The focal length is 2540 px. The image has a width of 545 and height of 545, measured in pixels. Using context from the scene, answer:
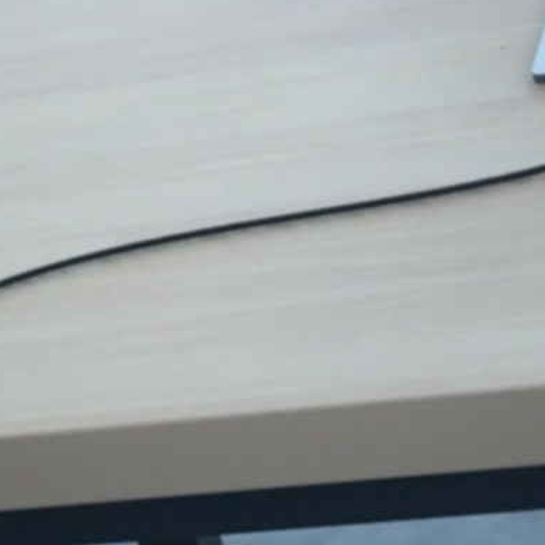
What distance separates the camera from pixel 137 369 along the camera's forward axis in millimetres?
1150

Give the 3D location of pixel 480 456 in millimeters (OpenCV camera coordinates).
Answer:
(88, 78, 1074)

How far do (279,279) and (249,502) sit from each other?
0.344 feet

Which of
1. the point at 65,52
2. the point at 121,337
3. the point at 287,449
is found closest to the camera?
the point at 287,449

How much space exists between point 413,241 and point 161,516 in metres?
0.176

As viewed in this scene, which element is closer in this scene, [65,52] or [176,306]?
[176,306]

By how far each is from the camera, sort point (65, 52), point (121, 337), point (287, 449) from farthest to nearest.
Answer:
point (65, 52)
point (121, 337)
point (287, 449)

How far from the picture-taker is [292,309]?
116.2 centimetres

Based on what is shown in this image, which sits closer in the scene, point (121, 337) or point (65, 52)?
point (121, 337)

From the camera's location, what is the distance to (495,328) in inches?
43.27

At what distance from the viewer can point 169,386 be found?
1.128 metres

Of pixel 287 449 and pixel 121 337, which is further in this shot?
pixel 121 337

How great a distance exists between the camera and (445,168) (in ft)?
4.101

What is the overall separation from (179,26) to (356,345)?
443 millimetres

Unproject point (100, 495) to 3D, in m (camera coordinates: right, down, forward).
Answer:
(-0.077, 0.099, 1.131)

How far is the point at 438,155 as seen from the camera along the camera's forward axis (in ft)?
4.149

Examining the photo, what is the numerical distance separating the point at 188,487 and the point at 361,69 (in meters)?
0.347

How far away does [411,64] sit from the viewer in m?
1.373

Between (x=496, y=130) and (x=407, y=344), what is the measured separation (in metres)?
0.203

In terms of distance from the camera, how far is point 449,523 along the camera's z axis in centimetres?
233.9

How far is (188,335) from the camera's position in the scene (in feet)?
3.824

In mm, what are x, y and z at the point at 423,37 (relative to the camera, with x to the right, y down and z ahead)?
(83, -130, 1401)

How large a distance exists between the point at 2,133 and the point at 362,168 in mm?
258
